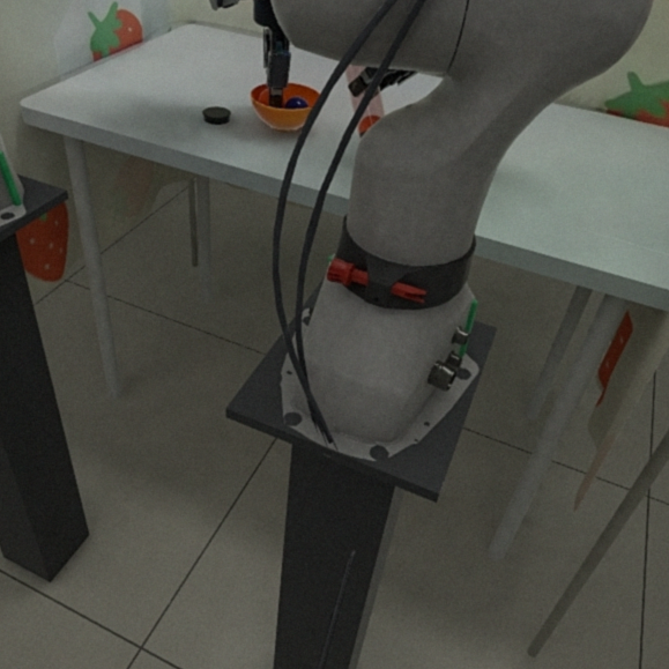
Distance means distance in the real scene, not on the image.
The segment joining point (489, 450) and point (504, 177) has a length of 2.5 feet.
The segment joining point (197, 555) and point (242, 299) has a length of 2.6 feet.
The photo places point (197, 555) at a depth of 4.2 feet.
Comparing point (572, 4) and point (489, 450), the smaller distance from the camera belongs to point (572, 4).
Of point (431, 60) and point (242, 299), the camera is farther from point (242, 299).
